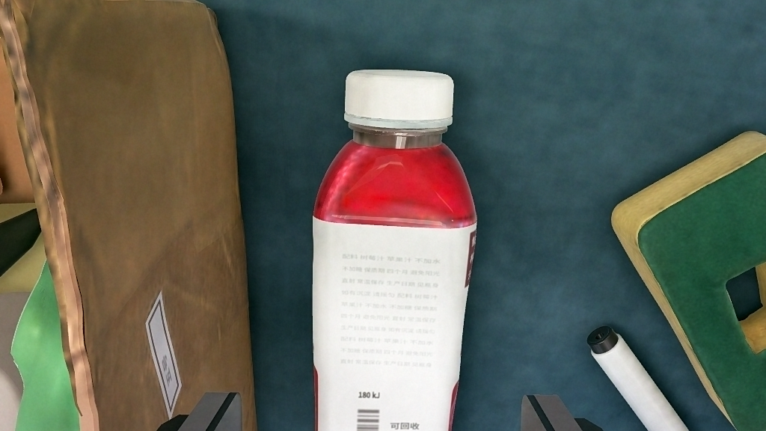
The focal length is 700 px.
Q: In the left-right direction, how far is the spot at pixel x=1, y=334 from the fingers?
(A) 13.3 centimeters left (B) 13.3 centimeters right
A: (A)
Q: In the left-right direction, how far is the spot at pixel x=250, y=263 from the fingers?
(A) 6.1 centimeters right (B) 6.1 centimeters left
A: (B)
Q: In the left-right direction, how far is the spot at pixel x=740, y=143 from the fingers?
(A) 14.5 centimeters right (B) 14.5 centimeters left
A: (A)
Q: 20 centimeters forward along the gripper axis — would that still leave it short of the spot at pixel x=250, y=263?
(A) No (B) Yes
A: (A)
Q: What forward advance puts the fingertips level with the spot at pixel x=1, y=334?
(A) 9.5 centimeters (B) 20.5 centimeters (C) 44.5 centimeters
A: (A)
